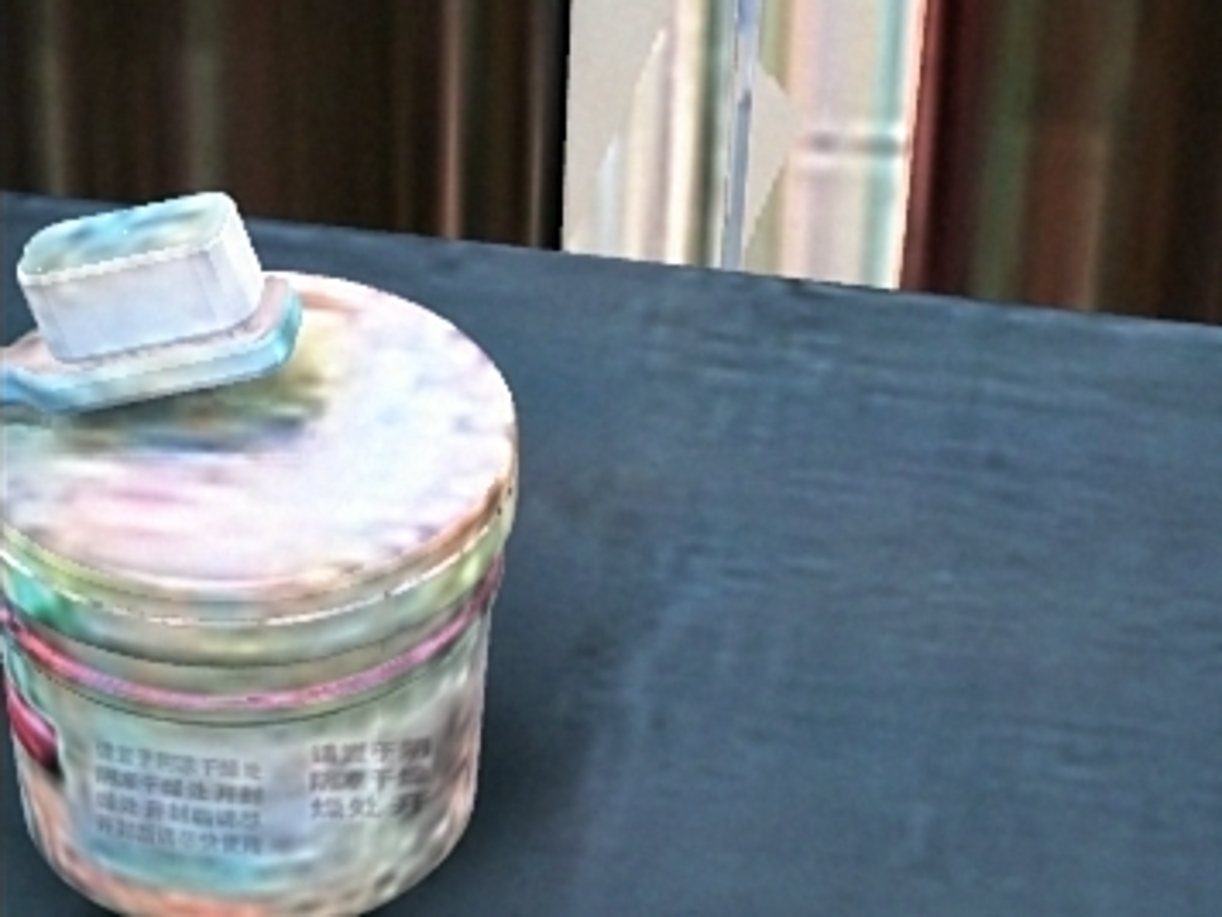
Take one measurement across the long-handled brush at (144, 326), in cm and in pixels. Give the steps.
Real span ≈ 1.8 cm
Edge pixels: (121, 209), (158, 394)
Span in pixels = √((158 - 121)² + (394 - 209)²) = 189 px
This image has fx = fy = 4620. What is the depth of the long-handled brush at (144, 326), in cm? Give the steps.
Depth = focal length · real span / span in pixels = 4620 · 1.8 / 189 = 44.0 cm
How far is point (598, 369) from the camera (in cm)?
53.9
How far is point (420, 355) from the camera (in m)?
0.457
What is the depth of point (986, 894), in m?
0.466
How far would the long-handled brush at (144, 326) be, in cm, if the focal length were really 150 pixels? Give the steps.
Depth = focal length · real span / span in pixels = 150 · 1.8 / 189 = 1.4 cm
